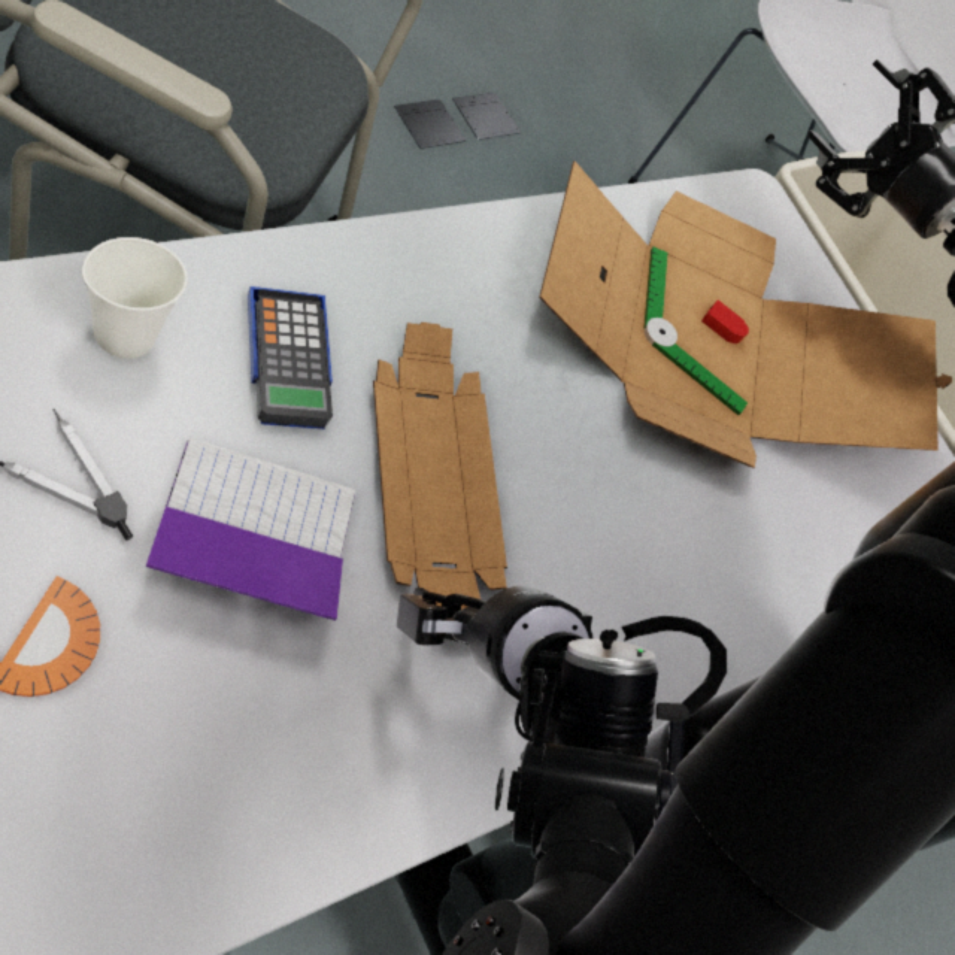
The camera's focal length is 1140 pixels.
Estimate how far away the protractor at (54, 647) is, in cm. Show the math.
Real size ≈ 8.7 cm
Edge pixels: (24, 696), (87, 597)
Apparent size = √((87 - 24)² + (696 - 597)²) = 117 px
Distance from the camera = focal length · real size / apparent size = 1140 · 8.7 / 117 = 84.8 cm
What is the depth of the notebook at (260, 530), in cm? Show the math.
Real size ≈ 14.9 cm
Edge pixels: (167, 501), (340, 556)
Apparent size = √((340 - 167)² + (556 - 501)²) = 182 px
Distance from the camera = focal length · real size / apparent size = 1140 · 14.9 / 182 = 93.3 cm
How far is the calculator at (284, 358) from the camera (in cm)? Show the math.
Real size ≈ 6.5 cm
Edge pixels: (256, 358), (327, 358)
Apparent size = 327 - 256 = 71 px
Distance from the camera = focal length · real size / apparent size = 1140 · 6.5 / 71 = 104.4 cm
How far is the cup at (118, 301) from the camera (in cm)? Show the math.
Real size ≈ 10.1 cm
Edge pixels: (96, 341), (153, 241)
Apparent size = √((153 - 96)² + (341 - 241)²) = 115 px
Distance from the camera = focal length · real size / apparent size = 1140 · 10.1 / 115 = 100.1 cm
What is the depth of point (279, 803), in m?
0.85
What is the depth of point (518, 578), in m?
1.02
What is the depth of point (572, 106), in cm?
256.9
